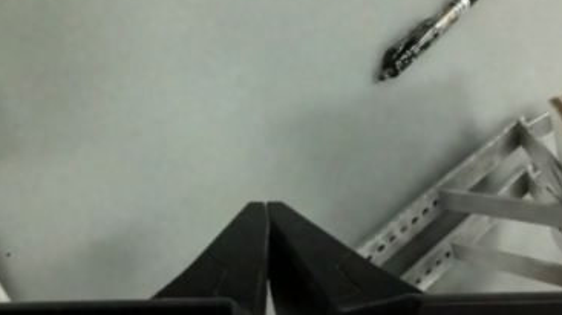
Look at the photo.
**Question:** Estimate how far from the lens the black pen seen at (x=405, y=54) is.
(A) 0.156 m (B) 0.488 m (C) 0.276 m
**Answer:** C

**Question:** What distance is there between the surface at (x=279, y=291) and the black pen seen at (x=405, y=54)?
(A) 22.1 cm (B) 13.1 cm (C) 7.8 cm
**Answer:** A

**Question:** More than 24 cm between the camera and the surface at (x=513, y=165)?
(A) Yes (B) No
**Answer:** A

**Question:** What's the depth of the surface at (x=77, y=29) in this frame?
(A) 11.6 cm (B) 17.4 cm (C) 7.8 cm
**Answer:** B

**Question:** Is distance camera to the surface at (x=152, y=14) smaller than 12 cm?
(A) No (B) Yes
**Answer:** A

